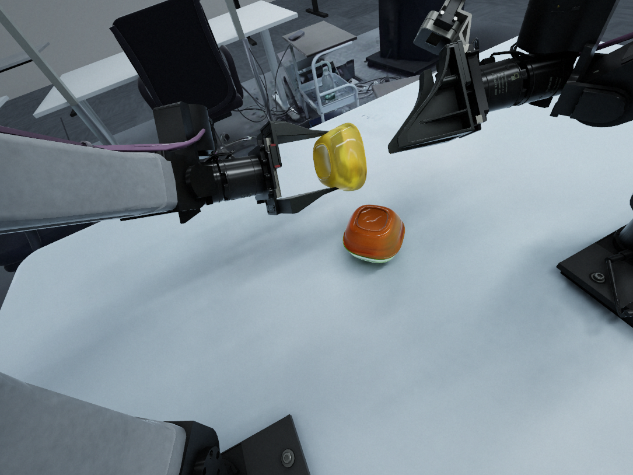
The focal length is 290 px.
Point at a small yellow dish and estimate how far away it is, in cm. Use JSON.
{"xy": [341, 145], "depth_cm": 37.8}
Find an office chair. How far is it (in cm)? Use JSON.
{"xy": [163, 45], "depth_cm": 142.5}
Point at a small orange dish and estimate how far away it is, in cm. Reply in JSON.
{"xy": [367, 229], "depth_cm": 45.0}
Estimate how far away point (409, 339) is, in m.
0.405
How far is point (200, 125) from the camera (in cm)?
36.6
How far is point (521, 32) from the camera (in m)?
0.324
